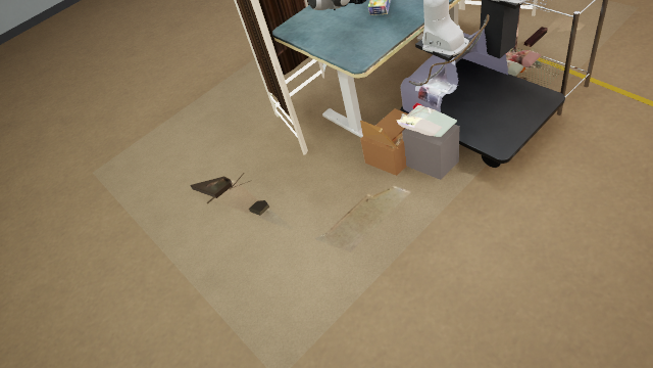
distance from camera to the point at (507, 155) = 2.46 m
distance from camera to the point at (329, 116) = 3.16 m
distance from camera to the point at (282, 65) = 3.17 m
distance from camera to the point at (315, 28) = 2.58 m
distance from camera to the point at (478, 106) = 2.73 m
